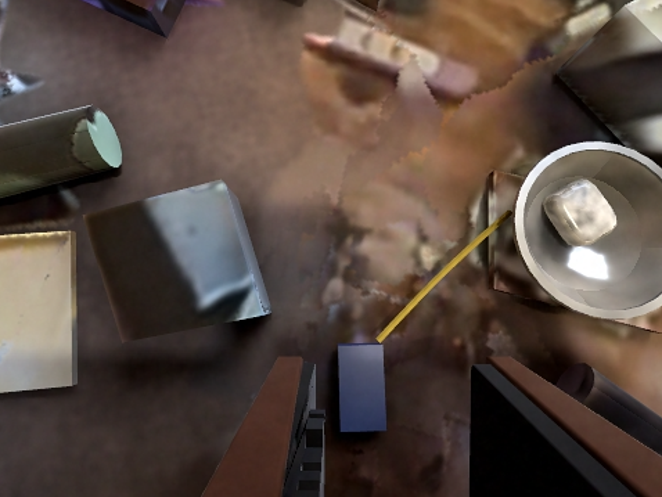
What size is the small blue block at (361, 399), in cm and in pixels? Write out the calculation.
Real span: about 1.9 cm
Opposite edges: (360, 343), (363, 431)
Apparent span = sqrt((363 - 360)^2 + (431 - 343)^2) = 88 px
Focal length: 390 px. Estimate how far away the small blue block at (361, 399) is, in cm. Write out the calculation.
Distance = focal length * real span / apparent span = 390 * 1.9 / 88 = 8.4 cm
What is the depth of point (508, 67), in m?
0.104
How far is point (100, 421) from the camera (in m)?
0.088
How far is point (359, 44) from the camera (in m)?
0.104
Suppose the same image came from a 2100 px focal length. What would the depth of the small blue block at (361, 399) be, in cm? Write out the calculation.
Distance = focal length * real span / apparent span = 2100 * 1.9 / 88 = 45.3 cm
